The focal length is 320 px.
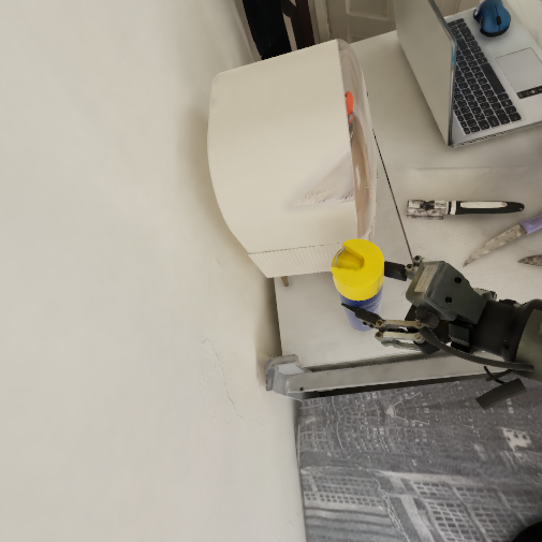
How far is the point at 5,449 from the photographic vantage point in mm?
159

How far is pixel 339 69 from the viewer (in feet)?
1.180

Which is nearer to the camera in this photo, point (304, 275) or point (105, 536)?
point (105, 536)

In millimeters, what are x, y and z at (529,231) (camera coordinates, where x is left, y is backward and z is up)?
(-449, -542, 69)

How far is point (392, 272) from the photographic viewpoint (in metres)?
0.384

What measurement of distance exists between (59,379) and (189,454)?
0.160 m

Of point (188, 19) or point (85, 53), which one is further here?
point (188, 19)

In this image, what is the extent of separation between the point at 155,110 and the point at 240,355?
1.115 ft

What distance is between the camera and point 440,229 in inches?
23.50

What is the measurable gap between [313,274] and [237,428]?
0.325 meters

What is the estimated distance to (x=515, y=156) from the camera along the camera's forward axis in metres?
0.608

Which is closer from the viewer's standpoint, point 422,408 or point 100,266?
point 100,266

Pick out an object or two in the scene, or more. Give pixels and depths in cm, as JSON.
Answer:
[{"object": "cream cosmetic organizer", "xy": [286, 195], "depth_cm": 37.1}, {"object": "grey laptop", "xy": [455, 91], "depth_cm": 67.7}, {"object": "purple handled knife", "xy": [501, 239], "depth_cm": 55.5}, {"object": "blue computer mouse", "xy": [499, 16], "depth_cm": 68.2}]

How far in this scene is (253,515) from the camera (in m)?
0.403

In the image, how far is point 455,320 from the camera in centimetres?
28.7

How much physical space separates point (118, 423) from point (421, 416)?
21.93 inches

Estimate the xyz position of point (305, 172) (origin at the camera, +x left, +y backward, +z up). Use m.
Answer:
(-0.039, -0.354, 0.110)

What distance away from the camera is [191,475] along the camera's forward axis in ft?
0.973
